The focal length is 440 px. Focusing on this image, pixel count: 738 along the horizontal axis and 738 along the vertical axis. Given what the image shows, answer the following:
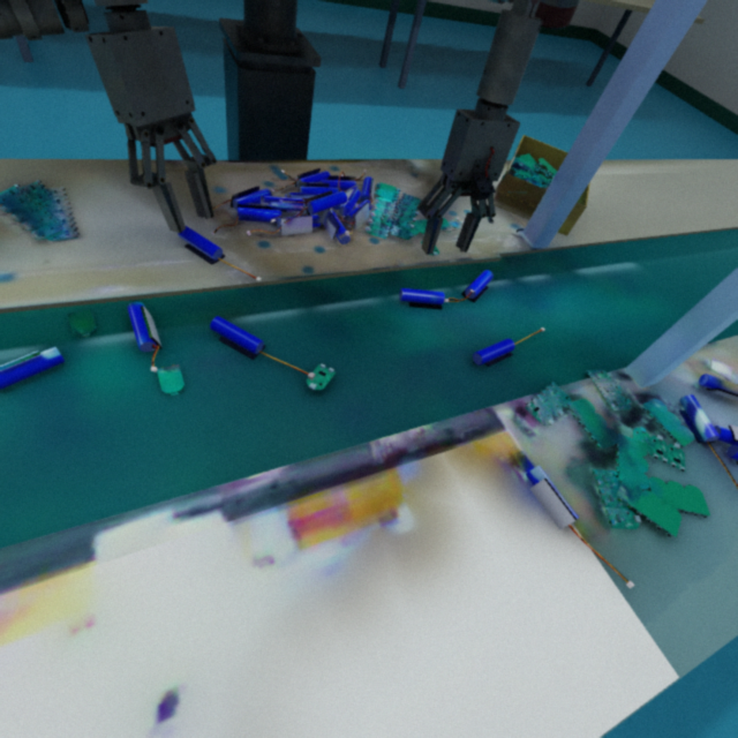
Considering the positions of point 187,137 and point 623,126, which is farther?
point 623,126

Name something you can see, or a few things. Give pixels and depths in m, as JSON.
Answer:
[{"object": "pale blue post", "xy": [571, 177], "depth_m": 0.726}]

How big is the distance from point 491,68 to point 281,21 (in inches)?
20.25

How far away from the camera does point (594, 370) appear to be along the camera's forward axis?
2.141 feet

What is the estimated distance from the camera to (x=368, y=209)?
759mm

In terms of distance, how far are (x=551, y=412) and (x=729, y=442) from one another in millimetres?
264

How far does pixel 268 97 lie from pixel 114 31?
49.7 cm

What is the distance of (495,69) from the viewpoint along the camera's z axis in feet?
1.765

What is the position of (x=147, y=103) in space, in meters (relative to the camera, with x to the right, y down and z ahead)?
(-0.245, -0.293, 0.481)

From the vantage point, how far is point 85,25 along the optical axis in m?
0.580

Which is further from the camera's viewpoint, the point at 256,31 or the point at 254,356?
the point at 256,31

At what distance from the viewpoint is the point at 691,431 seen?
61.5cm

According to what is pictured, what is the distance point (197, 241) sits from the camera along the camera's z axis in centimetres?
61.4

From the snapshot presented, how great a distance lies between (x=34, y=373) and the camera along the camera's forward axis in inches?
18.23

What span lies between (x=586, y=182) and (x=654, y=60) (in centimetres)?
18.0

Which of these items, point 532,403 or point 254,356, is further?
point 532,403

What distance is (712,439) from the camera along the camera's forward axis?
1.991 feet

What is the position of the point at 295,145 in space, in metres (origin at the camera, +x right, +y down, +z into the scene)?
(-0.167, -0.509, 0.996)
